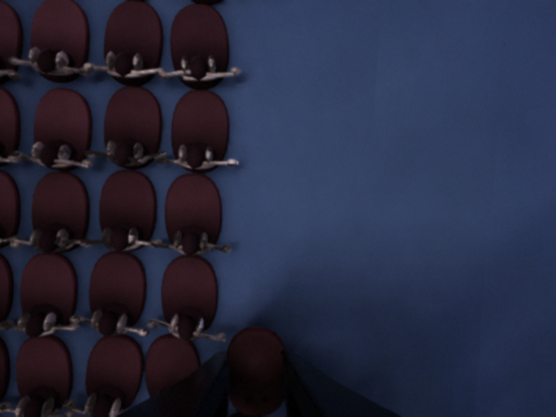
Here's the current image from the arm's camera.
Question: between the point at (x=251, y=380) and the point at (x=539, y=82) which is further from camera
Answer: the point at (x=539, y=82)

Question: depth from camera for the point at (x=551, y=290)
[millimeters]
Answer: 130 mm

Question: As seen in the photo, which lies farther from the camera: the point at (x=96, y=328) or the point at (x=543, y=92)?
Answer: the point at (x=543, y=92)

Question: Distance from the point at (x=539, y=82) to the point at (x=96, y=328)? [millimeters]
Answer: 219 mm

Question: Estimate depth: the point at (x=474, y=48). [millimeters]
Answer: 124 mm

Question: how far is it the point at (x=551, y=290) to the point at (x=543, y=92)
[millimeters]
Answer: 87 mm

